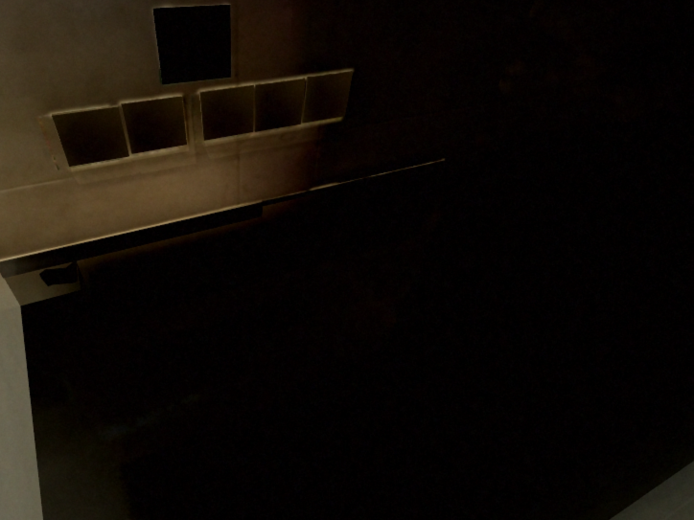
Q: Checking: how far is point 137,146 from point 107,110 in millimeters?
A: 70 millimetres
Q: Along the viewing direction, how far away is point 116,131 in millimeters?
A: 648 millimetres
Q: Estimate the real-world distance between point 116,131 and point 206,108. In millimeters, please.
A: 132 millimetres
Q: Depth estimate for point 204,107, please. In millimeters, please.
A: 690 millimetres
Q: What depth does the camera see point 107,110 at in millimeters?
A: 621 millimetres
Q: Could you estimate how far point 137,146 is from the camera in millimeters?
A: 681 millimetres
Q: I want to know how far point 206,108 is from the camera. In millimeters, please.
A: 693 millimetres
